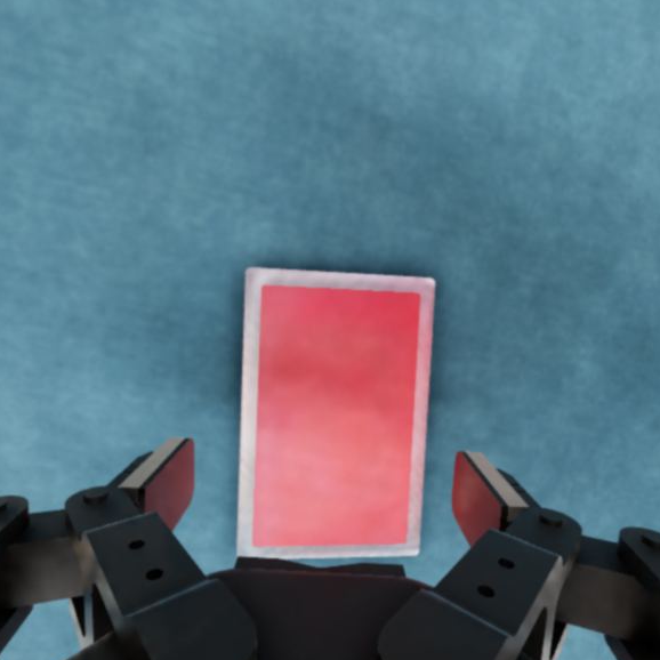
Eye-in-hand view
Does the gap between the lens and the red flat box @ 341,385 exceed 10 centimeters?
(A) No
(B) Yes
B
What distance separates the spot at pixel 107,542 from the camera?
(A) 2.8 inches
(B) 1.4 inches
A
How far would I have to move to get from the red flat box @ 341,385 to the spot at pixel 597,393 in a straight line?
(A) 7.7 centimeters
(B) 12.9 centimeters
B
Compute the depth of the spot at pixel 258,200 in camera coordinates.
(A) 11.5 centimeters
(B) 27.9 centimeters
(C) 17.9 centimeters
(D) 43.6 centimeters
C
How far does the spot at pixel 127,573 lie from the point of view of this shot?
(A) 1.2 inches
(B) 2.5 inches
B
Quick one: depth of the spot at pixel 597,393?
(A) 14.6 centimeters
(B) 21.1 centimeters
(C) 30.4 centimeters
B
